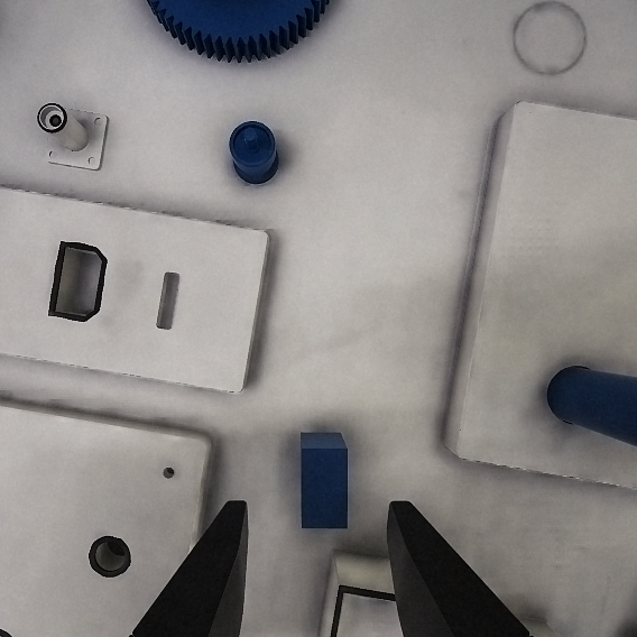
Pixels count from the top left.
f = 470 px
Let me know the depth of the small blue cylinder at pixel (255, 153).
0.135 metres.
does the spot at pixel (268, 501) sit further than 0.2 metres away from the lens
No.
Is the spot at pixel (221, 190) nearer than 0.07 metres to the camera or not?
No.
Compute the depth of the spot at pixel (227, 27) in camera coordinates.
0.138 metres.
please estimate depth for the spot at pixel (105, 214)
0.137 metres.
